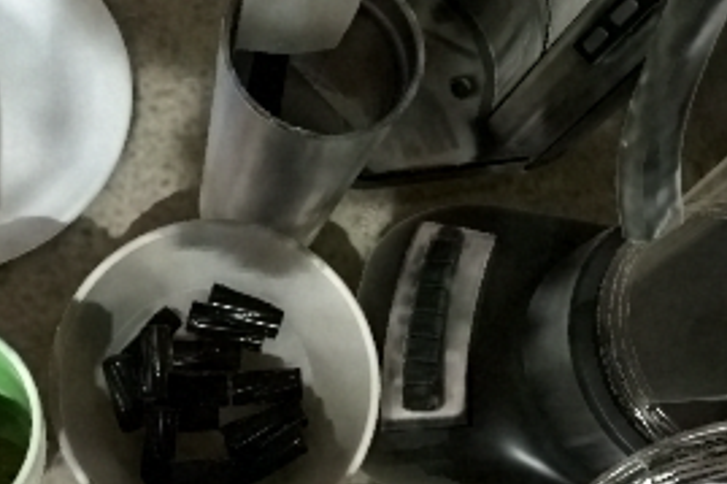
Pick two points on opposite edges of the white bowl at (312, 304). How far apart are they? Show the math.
Real size ≈ 15.5 cm
Opposite edges: (48, 385), (381, 385)
Size in pixels = 381 − 48 = 333 px
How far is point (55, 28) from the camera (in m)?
0.53
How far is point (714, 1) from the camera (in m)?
0.29
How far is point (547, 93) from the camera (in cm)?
48.3
